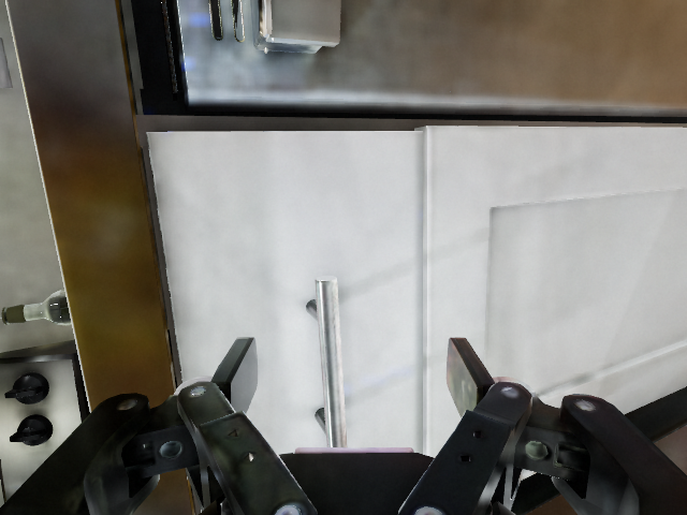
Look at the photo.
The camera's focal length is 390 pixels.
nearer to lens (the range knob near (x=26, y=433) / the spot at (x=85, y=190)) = the spot at (x=85, y=190)
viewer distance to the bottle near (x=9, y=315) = 63.8 cm
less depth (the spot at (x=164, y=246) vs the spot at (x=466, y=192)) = the spot at (x=164, y=246)
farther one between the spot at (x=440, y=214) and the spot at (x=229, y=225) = the spot at (x=440, y=214)
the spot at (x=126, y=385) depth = 20.0 cm
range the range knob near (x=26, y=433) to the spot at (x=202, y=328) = 65.1 cm
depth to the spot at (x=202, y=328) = 22.1 cm
